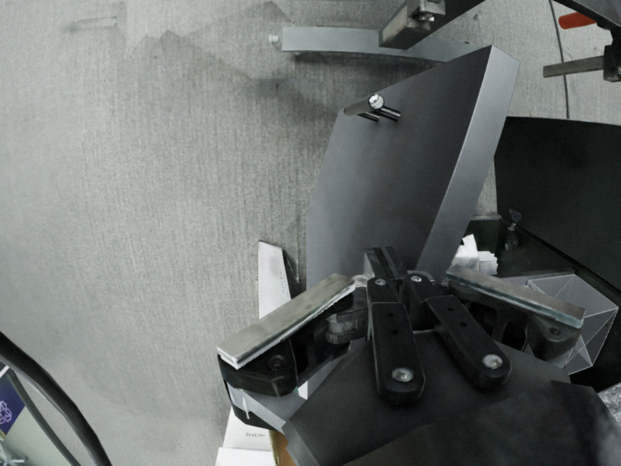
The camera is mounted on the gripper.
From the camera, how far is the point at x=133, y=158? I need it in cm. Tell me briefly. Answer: The distance from the camera to the point at x=133, y=158 is 92.7 cm.
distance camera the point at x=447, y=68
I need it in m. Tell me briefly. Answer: The distance between the lens and the point at x=447, y=68 is 0.170 m.
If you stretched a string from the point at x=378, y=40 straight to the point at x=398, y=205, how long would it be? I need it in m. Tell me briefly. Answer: The 3D distance between the point at x=378, y=40 and the point at x=398, y=205 comes to 0.747 m.
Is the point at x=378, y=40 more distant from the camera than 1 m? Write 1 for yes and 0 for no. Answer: 0
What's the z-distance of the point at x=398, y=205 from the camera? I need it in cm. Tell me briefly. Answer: The depth of the point at x=398, y=205 is 20.4 cm.
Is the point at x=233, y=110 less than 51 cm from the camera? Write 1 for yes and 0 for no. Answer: 0
